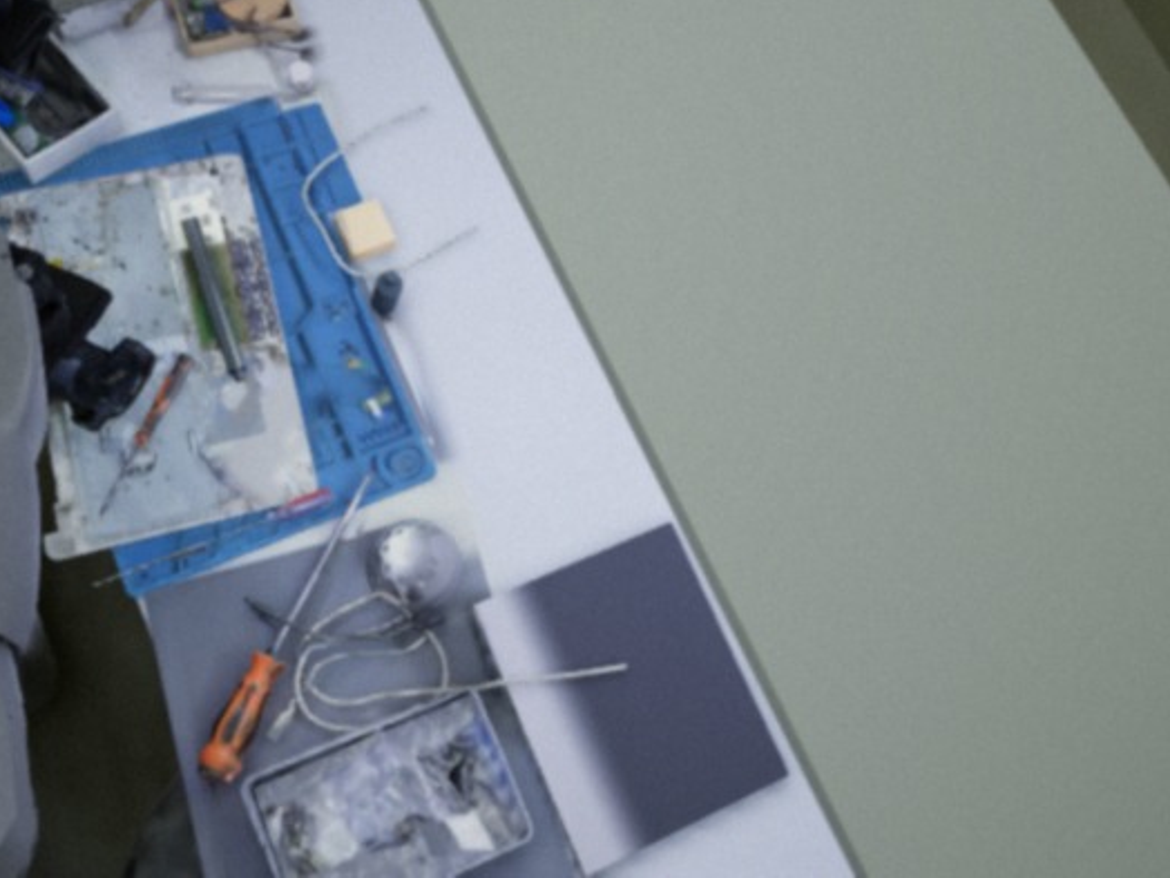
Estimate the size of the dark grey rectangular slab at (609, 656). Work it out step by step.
True size ≈ 25.8 cm
Edge pixels: (568, 565), (686, 826)
Size in pixels = sqrt((686 - 568)^2 + (826 - 565)^2) = 286 px
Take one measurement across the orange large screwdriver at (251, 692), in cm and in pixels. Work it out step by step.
True size ≈ 14.6 cm
Edge pixels: (210, 781), (284, 623)
Size in pixels = sqrt((284 - 210)^2 + (781 - 623)^2) = 174 px
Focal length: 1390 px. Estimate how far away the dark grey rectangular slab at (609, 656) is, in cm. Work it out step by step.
Distance from the camera = focal length * true size / size in pixels = 1390 * 25.8 / 286 = 125.4 cm
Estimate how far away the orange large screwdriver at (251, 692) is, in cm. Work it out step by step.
Distance from the camera = focal length * true size / size in pixels = 1390 * 14.6 / 174 = 116.6 cm
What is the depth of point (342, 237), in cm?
141.6
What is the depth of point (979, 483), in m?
0.652
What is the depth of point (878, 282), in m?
0.682
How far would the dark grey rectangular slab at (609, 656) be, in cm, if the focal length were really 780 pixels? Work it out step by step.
Distance from the camera = focal length * true size / size in pixels = 780 * 25.8 / 286 = 70.4 cm
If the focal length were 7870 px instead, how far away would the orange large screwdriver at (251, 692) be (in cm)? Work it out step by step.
Distance from the camera = focal length * true size / size in pixels = 7870 * 14.6 / 174 = 660.4 cm
